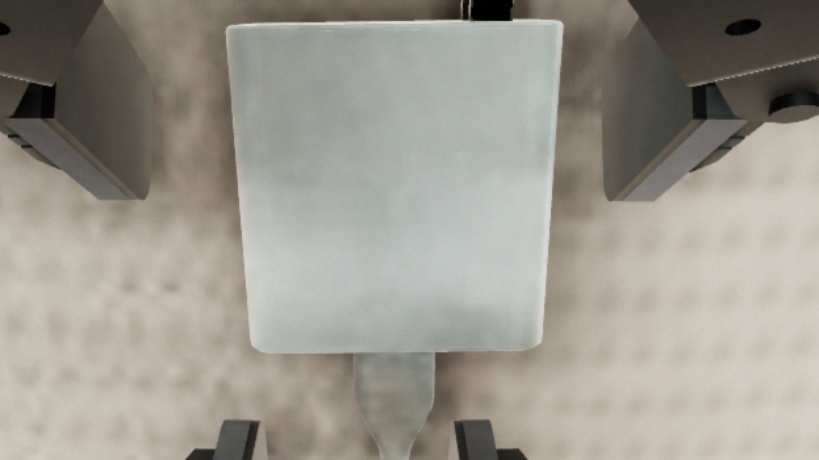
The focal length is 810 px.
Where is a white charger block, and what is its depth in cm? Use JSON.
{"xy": [375, 129], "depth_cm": 11.9}
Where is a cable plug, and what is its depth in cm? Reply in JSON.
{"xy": [398, 381], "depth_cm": 14.6}
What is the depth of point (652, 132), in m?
0.11
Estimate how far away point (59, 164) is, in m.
0.11
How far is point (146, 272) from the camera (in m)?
0.16
